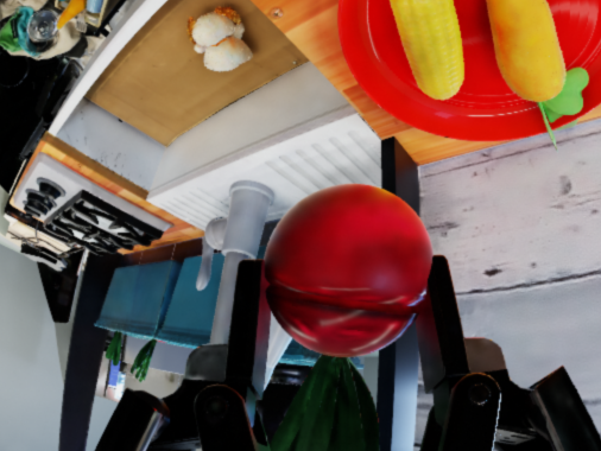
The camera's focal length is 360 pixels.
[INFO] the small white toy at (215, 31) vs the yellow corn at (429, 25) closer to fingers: The yellow corn
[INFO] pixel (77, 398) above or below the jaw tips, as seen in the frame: Below
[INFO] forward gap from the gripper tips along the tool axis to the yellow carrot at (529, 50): 91 millimeters
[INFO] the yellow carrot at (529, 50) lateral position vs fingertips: Right 93 millimeters
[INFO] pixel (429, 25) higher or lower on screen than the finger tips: Higher
